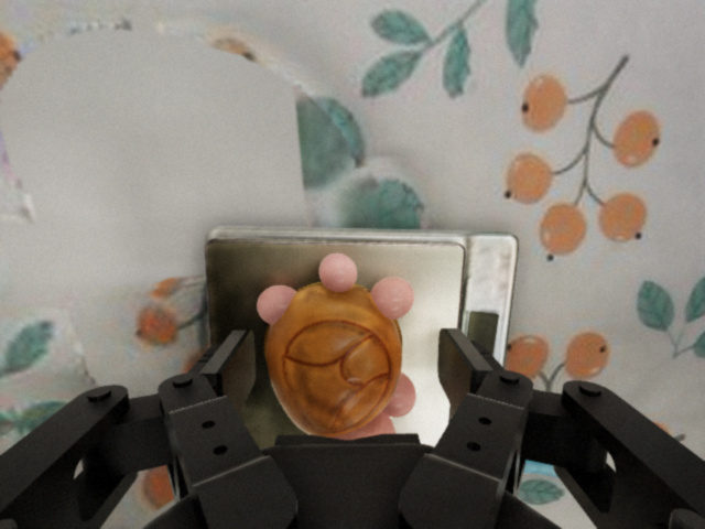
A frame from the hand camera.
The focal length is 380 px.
**Question:** Next: the surface at (153, 131) or the orange turtle toy at (312, 376), which is closer to the camera?
**Answer:** orange turtle toy at (312, 376)

**Question:** Estimate the true distance between the surface at (501, 240) and the orange turtle toy at (312, 376). Answer in cm.
**Answer:** 9.2

**Question:** Is the gap between the camera and the surface at (555, 485) smaller than 9.2 cm?
**Answer:** no

**Question:** For this image, determine the depth of the surface at (481, 220). Answer in cm.
**Answer:** 16.0

**Question:** Say the depth of the surface at (659, 176). Answer in cm.
**Answer:** 15.9

**Question:** What's the depth to the surface at (317, 235)? Answer in cm.
**Answer:** 14.9

**Question:** Say the depth of the surface at (145, 390). Answer in cm.
**Answer:** 17.2

